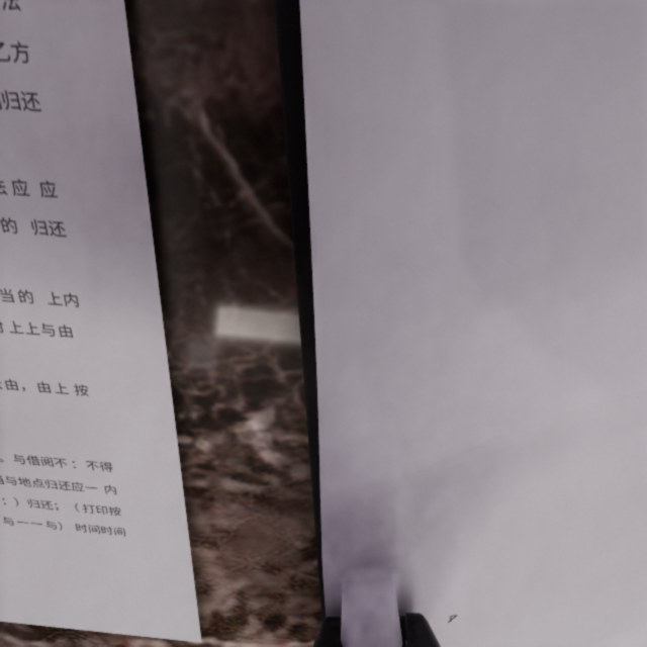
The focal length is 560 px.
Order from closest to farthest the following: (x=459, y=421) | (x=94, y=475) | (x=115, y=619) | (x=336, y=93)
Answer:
(x=336, y=93) → (x=459, y=421) → (x=94, y=475) → (x=115, y=619)

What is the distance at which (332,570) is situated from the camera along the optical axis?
87 mm

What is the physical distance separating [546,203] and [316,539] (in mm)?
119

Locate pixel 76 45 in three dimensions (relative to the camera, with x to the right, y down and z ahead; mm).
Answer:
(-45, -51, 102)

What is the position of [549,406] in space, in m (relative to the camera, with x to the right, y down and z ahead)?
(0.040, 0.015, 0.100)

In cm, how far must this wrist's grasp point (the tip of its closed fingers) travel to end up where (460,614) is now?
2.3

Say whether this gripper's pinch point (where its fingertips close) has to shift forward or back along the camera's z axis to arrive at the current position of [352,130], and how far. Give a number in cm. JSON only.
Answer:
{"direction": "back", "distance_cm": 2.7}

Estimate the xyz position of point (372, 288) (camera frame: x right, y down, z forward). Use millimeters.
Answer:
(7, -5, 78)

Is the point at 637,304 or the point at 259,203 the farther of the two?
the point at 259,203

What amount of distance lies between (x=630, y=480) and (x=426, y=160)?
0.09m

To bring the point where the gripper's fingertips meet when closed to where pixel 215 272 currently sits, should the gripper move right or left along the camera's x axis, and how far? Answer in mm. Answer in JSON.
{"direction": "left", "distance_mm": 32}

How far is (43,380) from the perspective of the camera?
141 mm

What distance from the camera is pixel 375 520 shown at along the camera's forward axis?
88 mm

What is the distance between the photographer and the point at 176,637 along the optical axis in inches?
7.45

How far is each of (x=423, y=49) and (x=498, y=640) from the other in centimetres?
11.8

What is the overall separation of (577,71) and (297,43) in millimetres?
49

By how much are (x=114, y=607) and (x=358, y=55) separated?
7.36 inches

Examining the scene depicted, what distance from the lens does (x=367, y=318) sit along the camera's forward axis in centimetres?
8.0

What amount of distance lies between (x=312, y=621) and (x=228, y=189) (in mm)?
143

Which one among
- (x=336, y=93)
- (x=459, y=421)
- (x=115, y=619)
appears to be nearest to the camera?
(x=336, y=93)

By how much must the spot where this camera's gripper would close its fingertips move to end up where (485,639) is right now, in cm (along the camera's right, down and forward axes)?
(2.6, 1.2, 2.3)

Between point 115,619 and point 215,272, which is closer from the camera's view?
point 215,272

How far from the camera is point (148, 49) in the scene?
0.341ft

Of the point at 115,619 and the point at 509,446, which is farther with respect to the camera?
the point at 115,619

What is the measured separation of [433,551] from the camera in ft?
0.31

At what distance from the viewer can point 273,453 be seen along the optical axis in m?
0.15

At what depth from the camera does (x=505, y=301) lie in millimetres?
87
